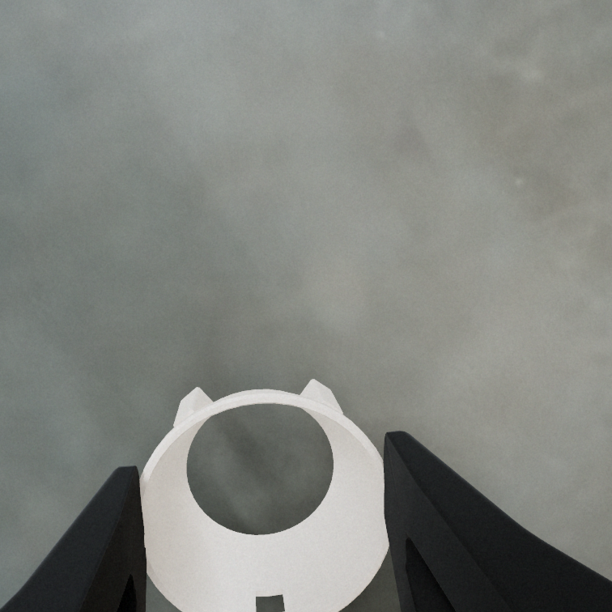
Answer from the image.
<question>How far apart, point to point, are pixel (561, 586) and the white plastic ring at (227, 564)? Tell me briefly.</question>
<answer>From pixel (561, 586) to the white plastic ring at (227, 564) it is 0.07 metres.</answer>
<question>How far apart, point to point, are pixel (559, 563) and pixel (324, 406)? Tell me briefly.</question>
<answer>From pixel (559, 563) to pixel (324, 406) it is 0.04 metres.</answer>
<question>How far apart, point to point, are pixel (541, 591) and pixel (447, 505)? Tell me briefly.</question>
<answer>From pixel (541, 591) to pixel (447, 505) it is 0.02 metres.</answer>
